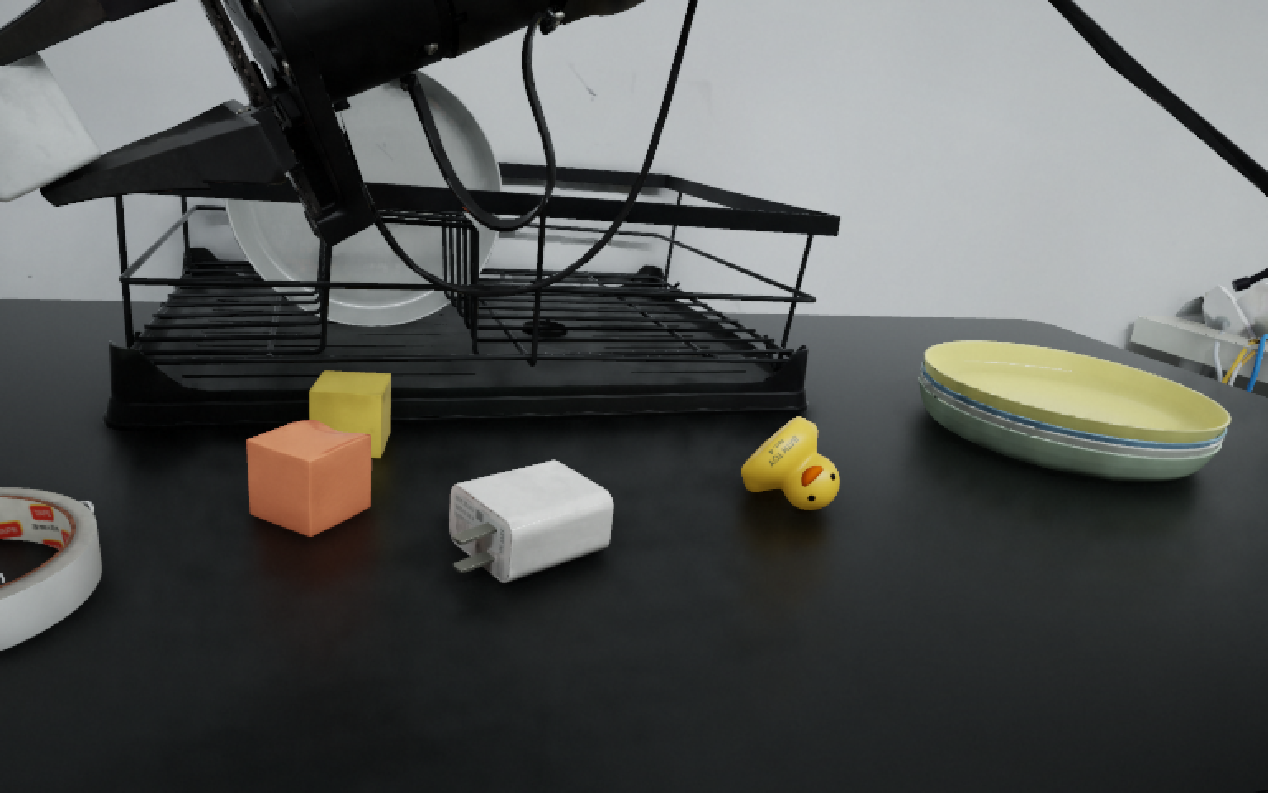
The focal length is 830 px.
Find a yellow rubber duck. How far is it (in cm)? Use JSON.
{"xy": [796, 465], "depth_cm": 40.1}
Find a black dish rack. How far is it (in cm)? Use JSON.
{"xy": [740, 205], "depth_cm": 63.4}
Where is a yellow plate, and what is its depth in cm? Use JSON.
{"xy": [1102, 394], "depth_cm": 60.2}
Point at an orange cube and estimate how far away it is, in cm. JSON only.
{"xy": [302, 456], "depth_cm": 33.1}
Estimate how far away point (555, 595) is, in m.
0.319
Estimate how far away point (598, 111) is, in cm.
74.2
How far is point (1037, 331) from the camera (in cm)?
89.2
